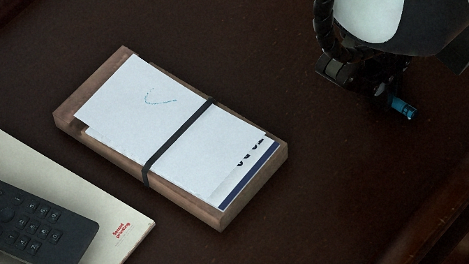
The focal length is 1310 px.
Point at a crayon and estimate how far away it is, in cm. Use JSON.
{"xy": [400, 103], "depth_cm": 97.8}
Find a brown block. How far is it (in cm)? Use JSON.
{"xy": [109, 66], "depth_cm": 100.2}
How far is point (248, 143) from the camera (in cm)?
94.7
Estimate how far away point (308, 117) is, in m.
0.989
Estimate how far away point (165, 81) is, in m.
0.985
